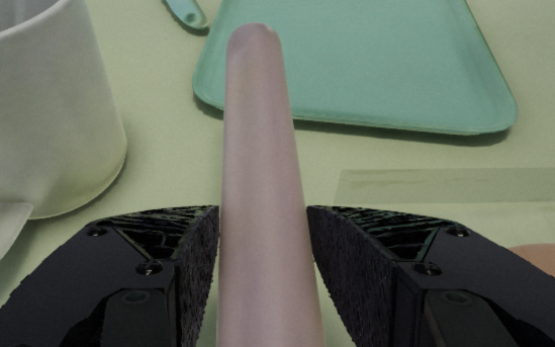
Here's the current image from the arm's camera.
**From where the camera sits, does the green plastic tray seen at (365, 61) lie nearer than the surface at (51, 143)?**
No

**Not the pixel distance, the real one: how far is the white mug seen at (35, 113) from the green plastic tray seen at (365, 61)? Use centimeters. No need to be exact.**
Roughly 24 centimeters.

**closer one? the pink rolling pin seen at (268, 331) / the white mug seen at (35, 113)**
That would be the pink rolling pin.

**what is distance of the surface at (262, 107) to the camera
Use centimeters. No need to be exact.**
That's 15 centimeters.

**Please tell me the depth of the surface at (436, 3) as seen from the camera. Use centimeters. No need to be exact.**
The camera is 37 centimeters from the surface at (436, 3).

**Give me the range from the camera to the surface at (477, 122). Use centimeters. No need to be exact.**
Roughly 26 centimeters.

